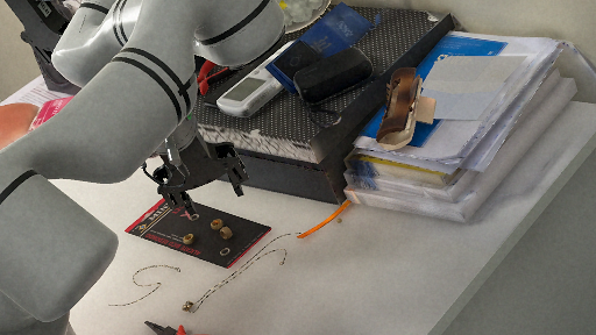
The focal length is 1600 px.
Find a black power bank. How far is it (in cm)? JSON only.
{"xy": [334, 70], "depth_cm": 179.5}
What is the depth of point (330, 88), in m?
1.785
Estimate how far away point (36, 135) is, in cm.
112.8
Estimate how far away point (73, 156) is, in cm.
113.9
